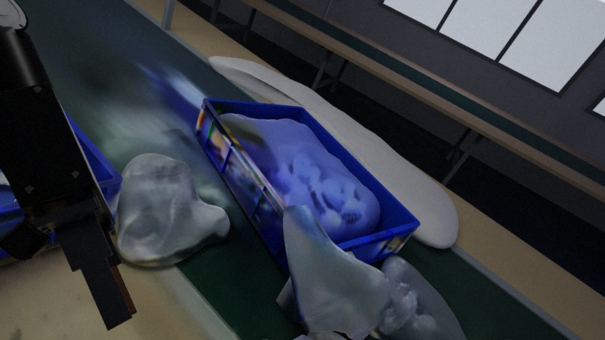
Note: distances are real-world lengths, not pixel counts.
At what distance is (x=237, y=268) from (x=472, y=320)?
63.5cm

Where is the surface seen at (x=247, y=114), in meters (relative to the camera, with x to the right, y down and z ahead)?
(-0.179, -0.183, 1.128)

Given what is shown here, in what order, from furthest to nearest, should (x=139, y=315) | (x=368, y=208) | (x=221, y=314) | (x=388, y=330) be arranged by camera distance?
(x=368, y=208) → (x=388, y=330) → (x=221, y=314) → (x=139, y=315)

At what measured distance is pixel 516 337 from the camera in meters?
0.914

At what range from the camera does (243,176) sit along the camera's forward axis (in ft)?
2.864

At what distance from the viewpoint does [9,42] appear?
29.2 centimetres

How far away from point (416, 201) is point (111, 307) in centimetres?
104.1

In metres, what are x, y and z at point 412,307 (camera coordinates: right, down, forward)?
(0.253, 0.317, 0.795)

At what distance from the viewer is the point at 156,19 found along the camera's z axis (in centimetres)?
176.5

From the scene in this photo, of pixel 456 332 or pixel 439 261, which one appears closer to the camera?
pixel 456 332

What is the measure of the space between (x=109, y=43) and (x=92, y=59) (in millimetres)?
190

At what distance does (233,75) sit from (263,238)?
930mm

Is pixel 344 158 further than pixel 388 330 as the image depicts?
Yes

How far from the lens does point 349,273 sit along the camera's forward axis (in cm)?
61.7

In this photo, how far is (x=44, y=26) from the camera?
4.066ft

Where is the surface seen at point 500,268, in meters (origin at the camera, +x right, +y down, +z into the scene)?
(0.664, 0.330, 1.156)

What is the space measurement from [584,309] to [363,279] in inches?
40.25

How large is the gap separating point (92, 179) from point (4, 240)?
90 millimetres

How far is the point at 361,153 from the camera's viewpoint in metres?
1.285

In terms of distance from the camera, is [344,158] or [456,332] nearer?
[456,332]

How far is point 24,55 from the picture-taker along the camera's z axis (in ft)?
0.972

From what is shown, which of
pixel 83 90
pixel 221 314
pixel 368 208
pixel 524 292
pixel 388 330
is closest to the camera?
pixel 221 314

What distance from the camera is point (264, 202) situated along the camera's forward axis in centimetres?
81.1
